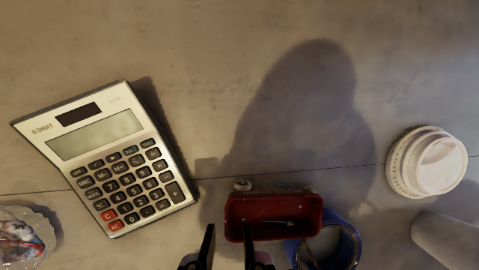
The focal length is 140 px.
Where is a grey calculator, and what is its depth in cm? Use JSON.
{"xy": [138, 160], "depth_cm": 14.6}
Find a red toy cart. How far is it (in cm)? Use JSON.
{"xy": [305, 212], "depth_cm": 16.6}
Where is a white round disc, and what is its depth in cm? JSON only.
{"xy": [400, 190], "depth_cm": 19.8}
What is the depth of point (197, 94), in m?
0.16
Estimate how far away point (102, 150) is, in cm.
14.2
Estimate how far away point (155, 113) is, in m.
0.16
